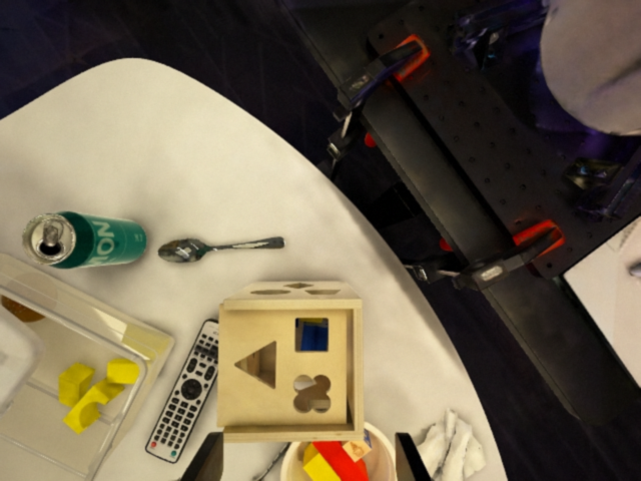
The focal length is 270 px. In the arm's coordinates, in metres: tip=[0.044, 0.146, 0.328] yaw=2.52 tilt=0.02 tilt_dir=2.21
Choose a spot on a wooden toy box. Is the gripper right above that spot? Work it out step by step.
Wooden toy box: at (248, 387)
Going straight down, the gripper lands at: (312, 317)
Gap right in the picture ≈ -0.064 m
Gap up in the picture ≈ -0.041 m
Picture right, in the arm's axes = (cos(yaw), sin(yaw)) = (cos(2.52), sin(2.52)) = (-0.813, 0.582)
Picture up, in the arm's axes = (-sin(yaw), cos(yaw)) = (-0.582, -0.813)
Move = gap right × picture right + gap up × picture up = -0.064 × (-0.813, 0.582) + (-0.041) × (-0.582, -0.813) = (0.076, -0.004) m
New position = tip + move = (0.044, 0.146) + (0.076, -0.004) = (0.120, 0.142) m
Length of the move = √(0.076² + (-0.004)²) = 0.076 m
Lined up (within 0.02 m)? 0.076 ≥ 0.02, so no
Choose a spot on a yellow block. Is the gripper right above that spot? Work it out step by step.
Yellow block: at (79, 414)
Going straight down, the gripper lands at: (312, 317)
Gap right in the picture ≈ -0.315 m
Gap up in the picture ≈ -0.122 m
Picture right, in the arm's axes = (cos(yaw), sin(yaw)) = (cos(2.52), sin(2.52)) = (-0.813, 0.582)
Picture up, in the arm's axes = (-sin(yaw), cos(yaw)) = (-0.582, -0.813)
Move = gap right × picture right + gap up × picture up = -0.315 × (-0.813, 0.582) + (-0.122) × (-0.582, -0.813) = (0.327, -0.084) m
New position = tip + move = (0.044, 0.146) + (0.327, -0.084) = (0.371, 0.062) m
Length of the move = √(0.327² + (-0.084)²) = 0.338 m
Lined up (within 0.02 m)? 0.338 ≥ 0.02, so no
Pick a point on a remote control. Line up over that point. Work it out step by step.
Remote control: at (204, 374)
Going straight down, the gripper lands at: (312, 317)
Gap right in the picture ≈ -0.153 m
Gap up in the picture ≈ -0.076 m
Picture right, in the arm's axes = (cos(yaw), sin(yaw)) = (cos(2.52), sin(2.52)) = (-0.813, 0.582)
Picture up, in the arm's axes = (-sin(yaw), cos(yaw)) = (-0.582, -0.813)
Move = gap right × picture right + gap up × picture up = -0.153 × (-0.813, 0.582) + (-0.076) × (-0.582, -0.813) = (0.169, -0.027) m
New position = tip + move = (0.044, 0.146) + (0.169, -0.027) = (0.213, 0.119) m
Length of the move = √(0.169² + (-0.027)²) = 0.171 m
Lined up already (within 0.02 m)? 0.171 ≥ 0.02, so no
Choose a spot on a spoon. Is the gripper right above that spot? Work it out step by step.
Spoon: at (185, 252)
Going straight down, the gripper lands at: (312, 317)
Gap right in the picture ≈ -0.190 m
Gap up in the picture ≈ 0.097 m
Picture right, in the arm's axes = (cos(yaw), sin(yaw)) = (cos(2.52), sin(2.52)) = (-0.813, 0.582)
Picture up, in the arm's axes = (-sin(yaw), cos(yaw)) = (-0.582, -0.813)
Move = gap right × picture right + gap up × picture up = -0.190 × (-0.813, 0.582) + 0.097 × (-0.582, -0.813) = (0.098, -0.189) m
New position = tip + move = (0.044, 0.146) + (0.098, -0.189) = (0.142, -0.043) m
Length of the move = √(0.098² + (-0.189)²) = 0.213 m
Lined up (within 0.02 m)? 0.213 ≥ 0.02, so no
